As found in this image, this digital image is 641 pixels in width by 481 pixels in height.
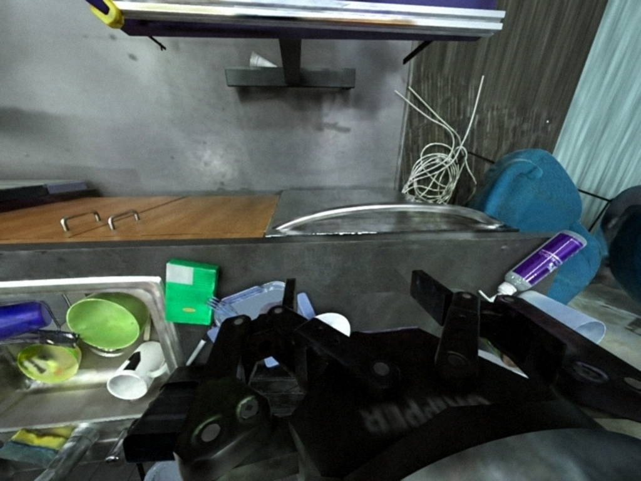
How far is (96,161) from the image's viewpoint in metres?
1.070

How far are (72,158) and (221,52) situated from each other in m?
0.897

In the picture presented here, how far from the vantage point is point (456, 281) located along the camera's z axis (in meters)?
0.493

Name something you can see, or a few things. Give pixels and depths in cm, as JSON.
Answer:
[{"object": "green box", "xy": [187, 307], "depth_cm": 41.4}, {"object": "white mug", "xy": [141, 377], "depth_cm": 52.2}, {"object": "purple pump bottle", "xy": [528, 276], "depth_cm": 45.7}]

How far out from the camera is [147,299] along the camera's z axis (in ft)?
1.389

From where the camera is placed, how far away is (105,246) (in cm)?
39.1

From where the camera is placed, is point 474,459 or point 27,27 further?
point 27,27

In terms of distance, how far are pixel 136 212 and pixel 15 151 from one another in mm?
1030

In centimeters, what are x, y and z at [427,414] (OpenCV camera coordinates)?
(3.0, 4.9, 6.1)

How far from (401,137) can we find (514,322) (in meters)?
1.283

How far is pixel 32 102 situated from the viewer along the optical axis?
3.160 feet

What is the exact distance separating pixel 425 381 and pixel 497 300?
7.2 centimetres

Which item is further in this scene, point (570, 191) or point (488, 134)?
point (488, 134)

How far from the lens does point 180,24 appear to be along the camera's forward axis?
34.3 cm

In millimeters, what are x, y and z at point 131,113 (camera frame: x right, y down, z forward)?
(-893, -603, 1016)

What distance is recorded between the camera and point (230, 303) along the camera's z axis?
432mm

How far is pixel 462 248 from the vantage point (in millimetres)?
462

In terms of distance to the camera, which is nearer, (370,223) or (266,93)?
(370,223)
